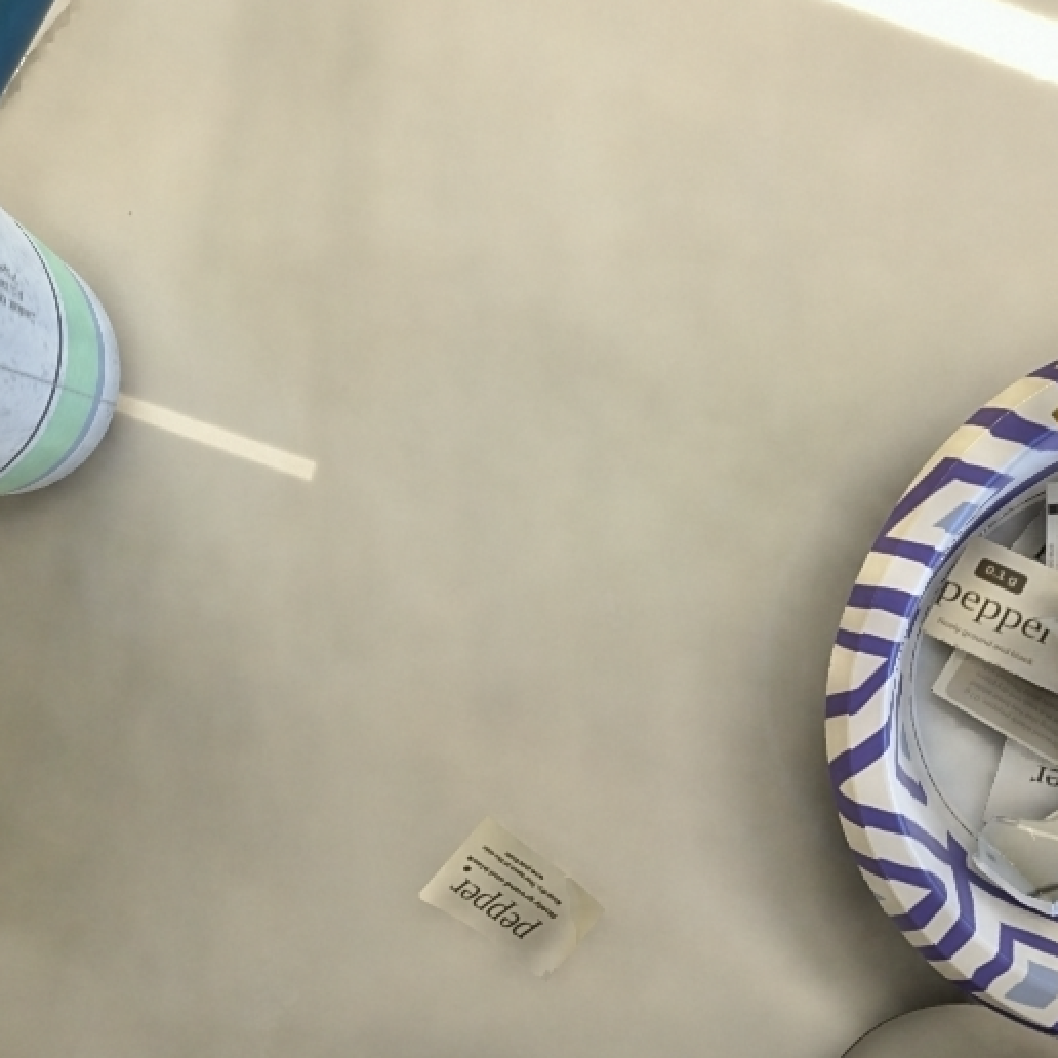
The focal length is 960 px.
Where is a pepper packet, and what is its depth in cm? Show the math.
Pixel: (505, 890)
Edge pixels: (453, 856), (573, 947)
Apparent size = sqrt((573 - 453)^2 + (947 - 856)^2) = 151 px
Real size ≈ 3.8 cm
Distance = focal length * real size / apparent size = 960 * 3.8 / 151 = 24.2 cm
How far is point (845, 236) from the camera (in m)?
0.224
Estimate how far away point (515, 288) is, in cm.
22.6
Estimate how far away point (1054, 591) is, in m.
0.220
